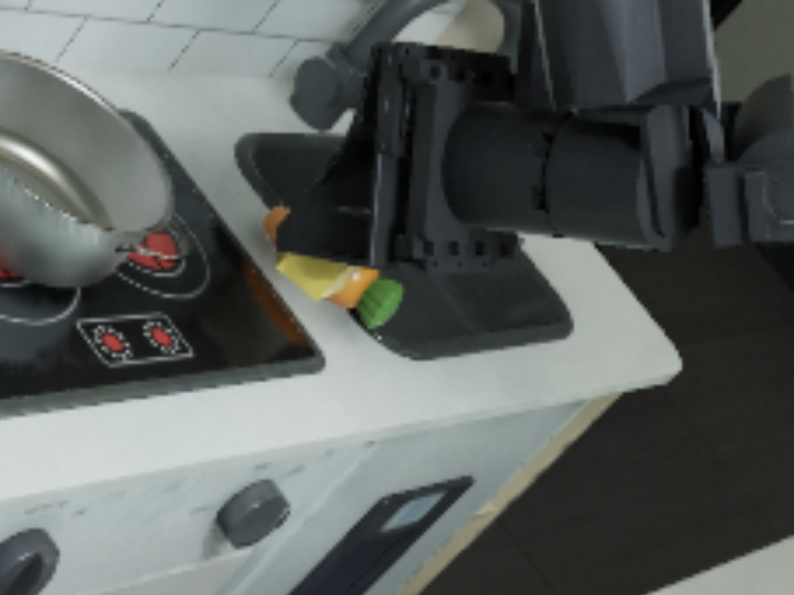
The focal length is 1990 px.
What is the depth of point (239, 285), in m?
1.09
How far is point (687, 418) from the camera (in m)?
2.81
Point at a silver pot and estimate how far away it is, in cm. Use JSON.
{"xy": [22, 131], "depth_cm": 101.4}
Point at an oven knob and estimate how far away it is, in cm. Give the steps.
Location: (267, 498)
Endpoints: (224, 535), (283, 491)
Size in pixels = sqrt((283 - 224)^2 + (535 - 491)^2) = 74 px
Actual size: about 4.0 cm
Distance from the camera = focal length * actual size / size in pixels = 1990 * 4.0 / 74 = 107.6 cm
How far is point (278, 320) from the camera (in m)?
1.09
